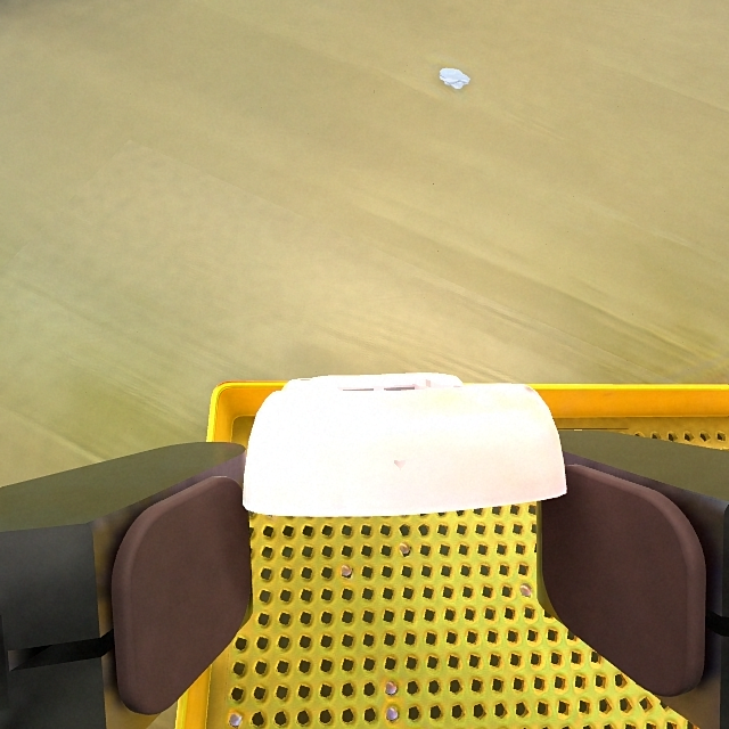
Comparing how far the plastic housing @ <367, 441> and the surface at <325, 579> are from the camera, the nearer is the plastic housing @ <367, 441>.
The plastic housing @ <367, 441> and the yellow perforated tray @ <203, 701> sit about 0.13 metres from each other.
The range from the camera to the yellow perforated tray @ <203, 701> is 0.16 metres.
The surface at <359, 506> has a depth from the camera of 0.08 metres.
The z-distance from the camera to the surface at <31, 606> is 0.06 metres.
